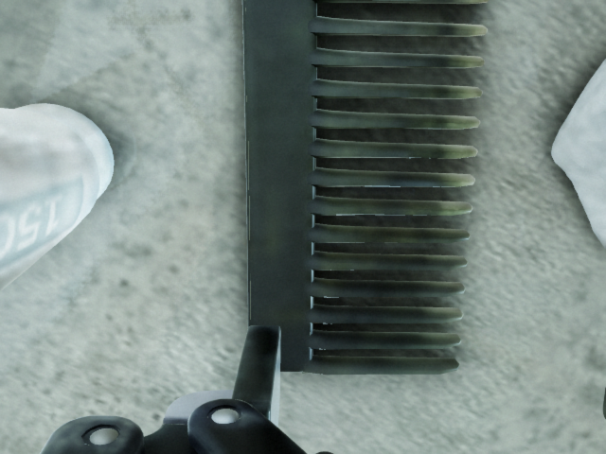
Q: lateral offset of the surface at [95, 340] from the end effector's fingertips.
Left by 4 inches
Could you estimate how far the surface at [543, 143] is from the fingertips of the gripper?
3 inches
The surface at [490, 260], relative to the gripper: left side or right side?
Right
